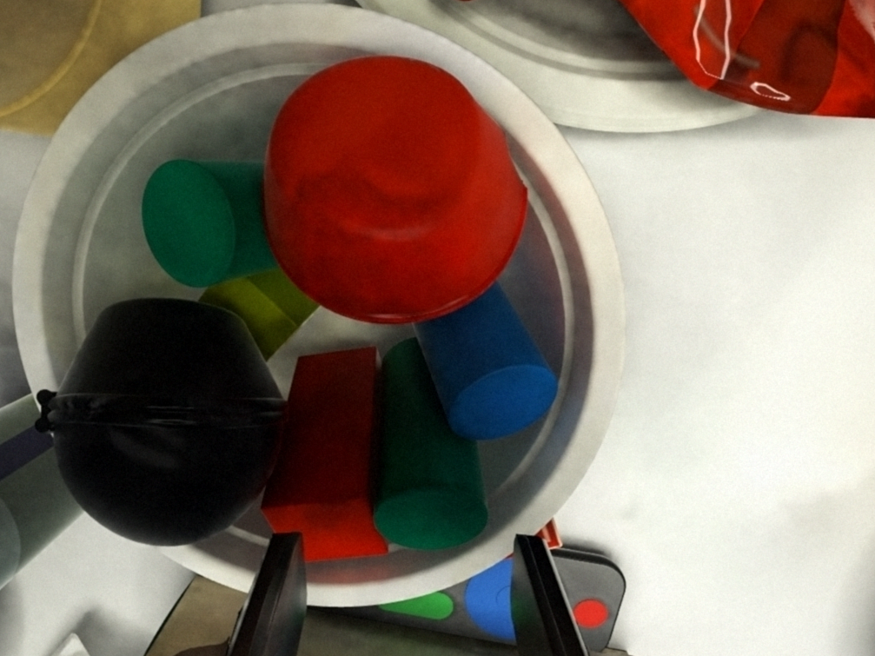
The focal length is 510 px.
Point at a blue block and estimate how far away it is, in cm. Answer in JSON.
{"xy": [500, 396], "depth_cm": 12.6}
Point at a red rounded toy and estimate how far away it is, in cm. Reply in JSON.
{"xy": [413, 154], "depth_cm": 9.4}
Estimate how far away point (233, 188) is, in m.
0.115
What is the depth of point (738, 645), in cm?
21.0
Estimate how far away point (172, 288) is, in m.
0.168
